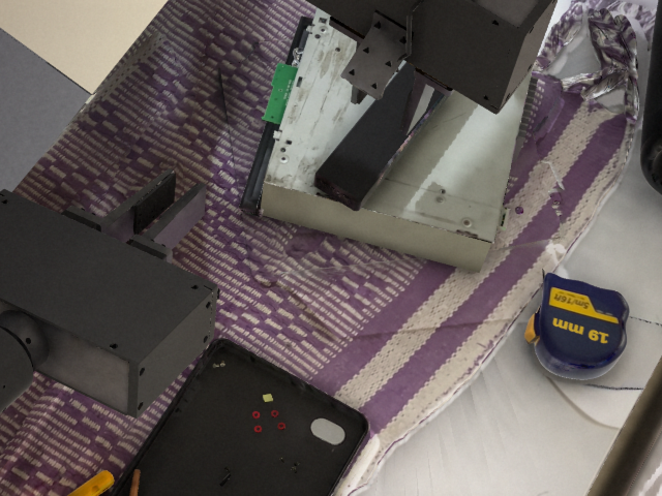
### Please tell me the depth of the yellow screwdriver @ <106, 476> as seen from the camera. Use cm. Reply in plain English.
100.1 cm or so.

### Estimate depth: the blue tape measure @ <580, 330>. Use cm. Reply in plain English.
Its depth is about 106.2 cm.

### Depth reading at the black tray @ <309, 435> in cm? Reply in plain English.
It's roughly 103.7 cm from the lens.

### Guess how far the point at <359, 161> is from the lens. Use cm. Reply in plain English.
About 106.6 cm.

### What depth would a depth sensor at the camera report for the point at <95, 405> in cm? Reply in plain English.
I'd say 103.5 cm.

